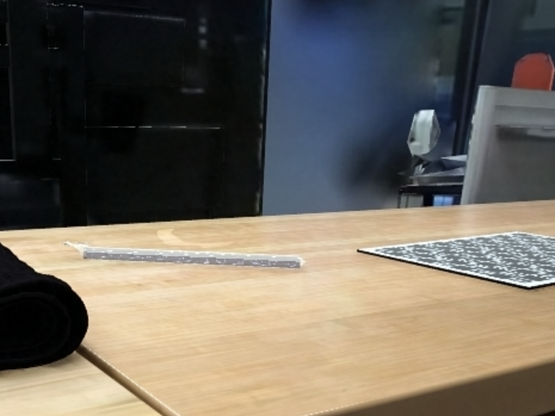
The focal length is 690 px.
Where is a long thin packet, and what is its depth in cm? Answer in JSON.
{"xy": [260, 260], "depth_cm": 66.0}
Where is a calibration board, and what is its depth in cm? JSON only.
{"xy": [548, 267], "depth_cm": 68.6}
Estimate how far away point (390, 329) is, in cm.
47.8
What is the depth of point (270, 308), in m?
0.53
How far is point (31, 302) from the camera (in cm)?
40.2
